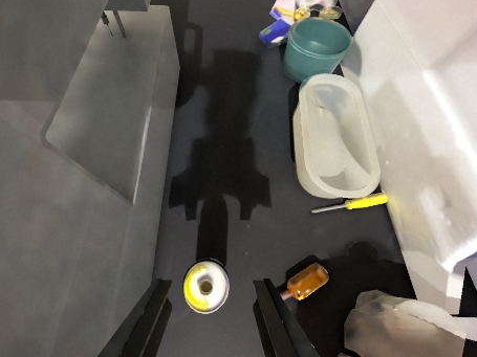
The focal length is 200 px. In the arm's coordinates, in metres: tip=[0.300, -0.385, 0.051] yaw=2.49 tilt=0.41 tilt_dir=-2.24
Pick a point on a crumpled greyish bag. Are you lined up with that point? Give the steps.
Crumpled greyish bag: at (430, 347)
Going straight down, the gripper lands at: (212, 290)
Error right in the picture ~ 0.177 m
Error up in the picture ~ -0.045 m
Picture right, in the arm's axes = (cos(yaw), sin(yaw)) = (cos(2.49), sin(2.49)) = (-0.795, 0.606)
Picture up, in the arm's axes = (-sin(yaw), cos(yaw)) = (-0.606, -0.795)
Move = error right * picture right + error up * picture up = 0.177 * (-0.795, 0.606) + (-0.045) * (-0.606, -0.795) = (-0.113, 0.143) m
Goal = tip + move = (0.300, -0.385) + (-0.113, 0.143) = (0.187, -0.242) m
Length of the move = sqrt((-0.113)**2 + 0.143**2) = 0.182 m
Lined up (within 0.02 m)? 0.182 >= 0.02, so no
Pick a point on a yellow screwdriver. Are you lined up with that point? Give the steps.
Yellow screwdriver: at (369, 199)
Going straight down, the gripper lands at: (212, 290)
Error right in the picture ~ 0.208 m
Error up in the picture ~ 0.097 m
Picture right, in the arm's axes = (cos(yaw), sin(yaw)) = (cos(2.49), sin(2.49)) = (-0.795, 0.606)
Picture up, in the arm's axes = (-sin(yaw), cos(yaw)) = (-0.606, -0.795)
Move = error right * picture right + error up * picture up = 0.208 * (-0.795, 0.606) + 0.097 * (-0.606, -0.795) = (-0.224, 0.049) m
Goal = tip + move = (0.300, -0.385) + (-0.224, 0.049) = (0.076, -0.336) m
Length of the move = sqrt((-0.224)**2 + 0.049**2) = 0.229 m
Lined up (within 0.02 m)? 0.229 >= 0.02, so no
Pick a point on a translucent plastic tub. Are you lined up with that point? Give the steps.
Translucent plastic tub: at (344, 163)
Going straight down, the gripper lands at: (212, 290)
Error right in the picture ~ 0.197 m
Error up in the picture ~ 0.156 m
Picture right, in the arm's axes = (cos(yaw), sin(yaw)) = (cos(2.49), sin(2.49)) = (-0.795, 0.606)
Picture up, in the arm's axes = (-sin(yaw), cos(yaw)) = (-0.606, -0.795)
Move = error right * picture right + error up * picture up = 0.197 * (-0.795, 0.606) + 0.156 * (-0.606, -0.795) = (-0.251, -0.005) m
Goal = tip + move = (0.300, -0.385) + (-0.251, -0.005) = (0.049, -0.390) m
Length of the move = sqrt((-0.251)**2 + (-0.005)**2) = 0.251 m
Lined up (within 0.02 m)? 0.251 >= 0.02, so no
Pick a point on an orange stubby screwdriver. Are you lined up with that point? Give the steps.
Orange stubby screwdriver: at (313, 272)
Going straight down, the gripper lands at: (212, 290)
Error right in the picture ~ 0.113 m
Error up in the picture ~ 0.009 m
Picture right, in the arm's axes = (cos(yaw), sin(yaw)) = (cos(2.49), sin(2.49)) = (-0.795, 0.606)
Picture up, in the arm's axes = (-sin(yaw), cos(yaw)) = (-0.606, -0.795)
Move = error right * picture right + error up * picture up = 0.113 * (-0.795, 0.606) + 0.009 * (-0.606, -0.795) = (-0.095, 0.061) m
Goal = tip + move = (0.300, -0.385) + (-0.095, 0.061) = (0.205, -0.324) m
Length of the move = sqrt((-0.095)**2 + 0.061**2) = 0.113 m
Lined up (within 0.02 m)? 0.113 >= 0.02, so no
